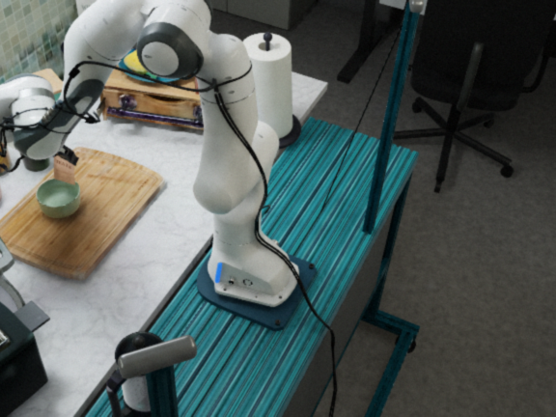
larger camera distance pixel (279, 369) or the green bowl located at (49, 194): green bowl located at (49, 194)
measured distance the green bowl located at (49, 194) to pixel (96, 97) (m): 0.58
pixel (327, 403) observed depth (m): 2.50
pixel (96, 97) depth estimate (m): 1.40
distance pixel (279, 369) to pixel (327, 403) (m): 0.97
camera-to-pixel (490, 403) distance (m): 2.54
pixel (232, 229) depth value (m): 1.59
pixel (490, 403) to pixel (389, 238) straight line (m): 0.73
